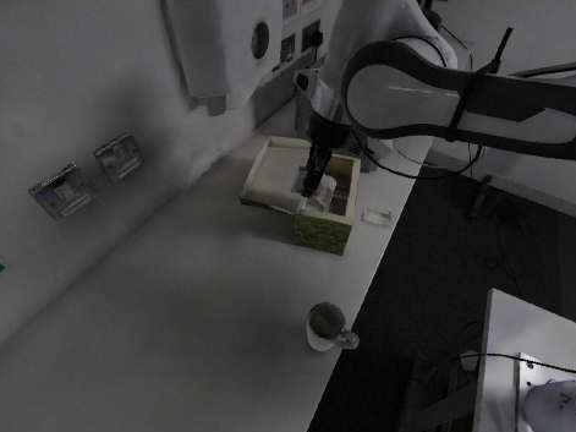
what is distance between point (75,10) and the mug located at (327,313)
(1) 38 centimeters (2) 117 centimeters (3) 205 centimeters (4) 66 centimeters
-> 4
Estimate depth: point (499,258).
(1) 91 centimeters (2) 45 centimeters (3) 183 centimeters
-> 3
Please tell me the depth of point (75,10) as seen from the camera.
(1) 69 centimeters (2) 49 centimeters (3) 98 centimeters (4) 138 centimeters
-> 2
